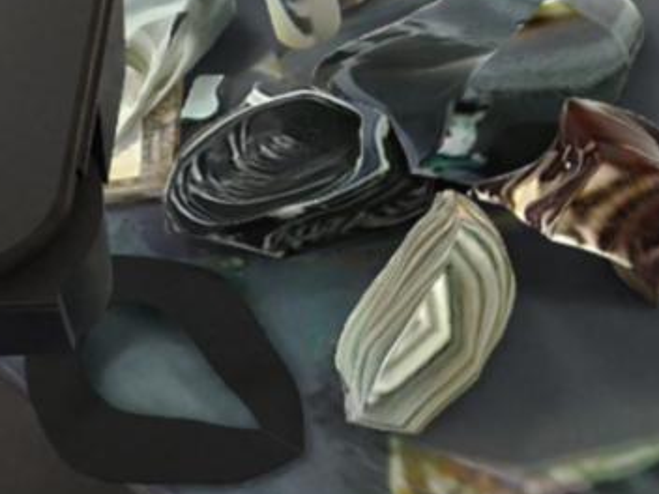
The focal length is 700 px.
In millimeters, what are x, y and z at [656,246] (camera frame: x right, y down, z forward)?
(248, 0, 531)

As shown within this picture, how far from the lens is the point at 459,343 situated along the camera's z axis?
508 mm

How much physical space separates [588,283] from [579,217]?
126mm

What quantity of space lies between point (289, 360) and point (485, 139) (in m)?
0.251

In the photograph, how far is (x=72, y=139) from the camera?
0.886 ft

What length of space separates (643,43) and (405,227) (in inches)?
12.57

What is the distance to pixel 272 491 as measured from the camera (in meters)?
0.549

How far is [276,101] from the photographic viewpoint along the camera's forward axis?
64.8 cm

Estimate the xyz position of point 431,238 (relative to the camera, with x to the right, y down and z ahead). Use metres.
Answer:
(0.079, -0.006, 0.541)

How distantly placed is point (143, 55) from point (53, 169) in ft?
1.708

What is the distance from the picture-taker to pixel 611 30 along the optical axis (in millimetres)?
641

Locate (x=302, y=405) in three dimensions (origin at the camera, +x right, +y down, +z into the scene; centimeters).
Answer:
(-2.3, 13.4, 58.1)

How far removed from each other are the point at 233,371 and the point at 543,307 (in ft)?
0.892

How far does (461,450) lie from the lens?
1.796 ft

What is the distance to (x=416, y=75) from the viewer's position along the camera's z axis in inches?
24.86

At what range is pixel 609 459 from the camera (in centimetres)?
53.1

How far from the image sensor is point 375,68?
65.3cm
